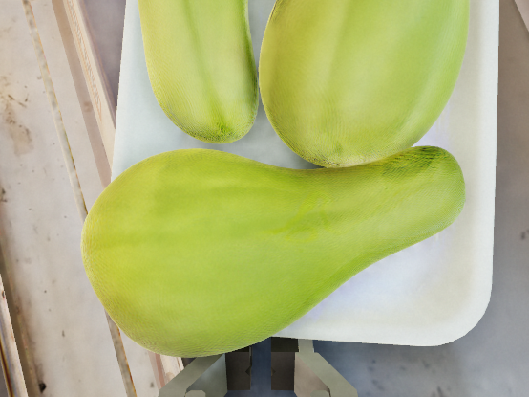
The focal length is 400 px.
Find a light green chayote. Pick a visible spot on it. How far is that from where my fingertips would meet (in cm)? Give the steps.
Where the fingertips would meet: pixel (261, 334), depth ~ 15.5 cm
Light green chayote: pixel (193, 60), depth ~ 12.3 cm
Forward = object depth - fingertip depth = 12.3 - 15.5 = -3.2 cm
Right of the fingertips ~ -2.0 cm
Down from the fingertips ~ -9.2 cm
Total distance = sqrt(forward**2 + right**2 + down**2) = sqrt((-3.2)**2 + (-2.0)**2 + (-9.2)**2) = 9.9 cm
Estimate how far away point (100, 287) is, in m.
0.116
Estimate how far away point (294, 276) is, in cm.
11.4
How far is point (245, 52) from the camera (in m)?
0.133
